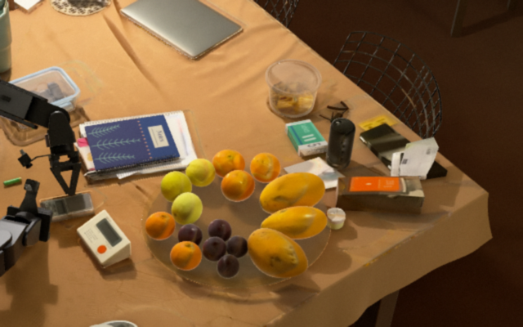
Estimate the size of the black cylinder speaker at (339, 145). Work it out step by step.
True size ≈ 13.7 cm
Endpoints: (336, 170), (344, 118)
Apparent size = √((344 − 336)² + (170 − 118)²) = 53 px
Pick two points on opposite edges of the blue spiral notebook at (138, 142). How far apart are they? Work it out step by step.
True size ≈ 21.2 cm
Endpoints: (90, 151), (173, 137)
Apparent size = √((173 − 90)² + (151 − 137)²) = 84 px
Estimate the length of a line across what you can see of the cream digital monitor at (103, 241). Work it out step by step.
True size ≈ 8.5 cm
Endpoints: (90, 252), (120, 229)
Apparent size = √((120 − 90)² + (252 − 229)²) = 38 px
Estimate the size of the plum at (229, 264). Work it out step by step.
True size ≈ 5.4 cm
Endpoints: (219, 275), (236, 258)
Apparent size = √((236 − 219)² + (275 − 258)²) = 24 px
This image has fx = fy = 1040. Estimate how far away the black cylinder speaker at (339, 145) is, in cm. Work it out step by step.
Distance = focal length × true size / apparent size = 1040 × 13.7 / 53 = 268.8 cm
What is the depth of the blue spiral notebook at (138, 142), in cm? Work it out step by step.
Distance = focal length × true size / apparent size = 1040 × 21.2 / 84 = 262.5 cm
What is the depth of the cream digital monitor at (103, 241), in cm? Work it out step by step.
Distance = focal length × true size / apparent size = 1040 × 8.5 / 38 = 232.6 cm
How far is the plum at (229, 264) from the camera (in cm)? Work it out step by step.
Distance = focal length × true size / apparent size = 1040 × 5.4 / 24 = 234.0 cm
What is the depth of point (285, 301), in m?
2.342
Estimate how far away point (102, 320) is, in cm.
227.3
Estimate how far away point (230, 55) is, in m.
2.959
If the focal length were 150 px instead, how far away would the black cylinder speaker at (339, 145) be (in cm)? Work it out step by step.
Distance = focal length × true size / apparent size = 150 × 13.7 / 53 = 38.8 cm
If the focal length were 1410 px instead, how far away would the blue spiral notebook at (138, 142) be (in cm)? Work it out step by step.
Distance = focal length × true size / apparent size = 1410 × 21.2 / 84 = 355.9 cm
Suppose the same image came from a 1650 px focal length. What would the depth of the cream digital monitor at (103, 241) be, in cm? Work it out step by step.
Distance = focal length × true size / apparent size = 1650 × 8.5 / 38 = 369.1 cm
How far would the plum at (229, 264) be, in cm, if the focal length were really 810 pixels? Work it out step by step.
Distance = focal length × true size / apparent size = 810 × 5.4 / 24 = 182.2 cm
